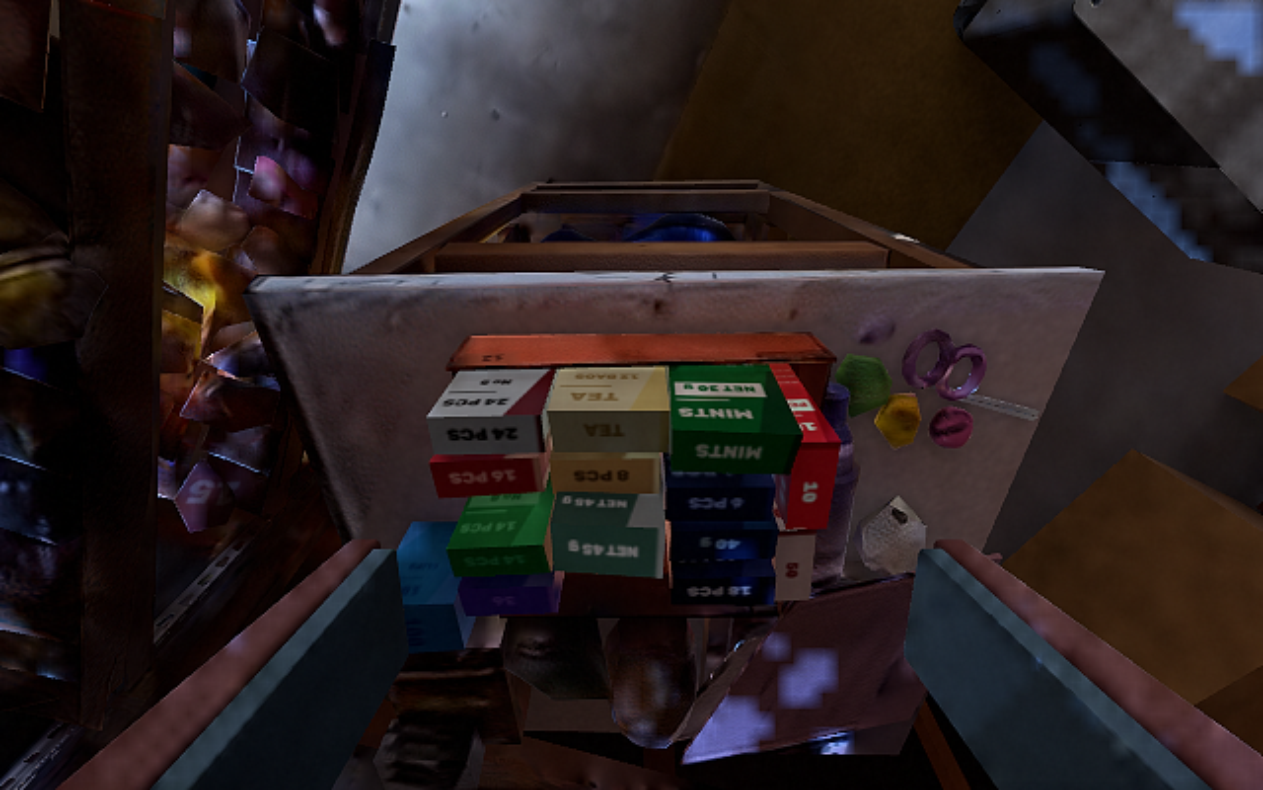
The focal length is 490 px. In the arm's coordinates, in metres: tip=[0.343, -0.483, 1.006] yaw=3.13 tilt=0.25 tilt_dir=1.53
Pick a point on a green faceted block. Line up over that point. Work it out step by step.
Green faceted block: at (869, 384)
Spot straight below the gripper: (636, 171)
Offset right in the image: about 0.140 m
Offset up in the image: about -0.068 m
Image right, in the arm's axes = (cos(yaw), sin(yaw)) = (cos(3.13), sin(3.13)) = (-1.000, 0.012)
Image up, in the arm's axes = (-sin(yaw), cos(yaw)) = (-0.012, -1.000)
Move = offset right * image right + offset up * image up = 0.140 * (-1.000, 0.012) + (-0.068) * (-0.012, -1.000) = (-0.139, 0.070) m
Goal = tip + move = (0.343, -0.483) + (-0.139, 0.070) = (0.204, -0.413) m
Length of the move = sqrt((-0.139)^2 + 0.070^2) = 0.156 m
Lined up before the move (within 0.02 m)? 0.156 >= 0.02, so no
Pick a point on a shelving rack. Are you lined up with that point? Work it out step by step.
Shelving rack: at (101, 125)
Spot straight below the gripper: (636, 171)
Offset right in the image: about -0.317 m
Offset up in the image: about 0.071 m
Image right, in the arm's axes = (cos(yaw), sin(yaw)) = (cos(3.13), sin(3.13)) = (-1.000, 0.012)
Image up, in the arm's axes = (-sin(yaw), cos(yaw)) = (-0.012, -1.000)
Move = offset right * image right + offset up * image up = -0.317 * (-1.000, 0.012) + 0.071 * (-0.012, -1.000) = (0.316, -0.075) m
Goal = tip + move = (0.343, -0.483) + (0.316, -0.075) = (0.659, -0.558) m
Length of the move = sqrt(0.316^2 + (-0.075)^2) = 0.325 m
Lined up (within 0.02 m)? 0.325 >= 0.02, so no
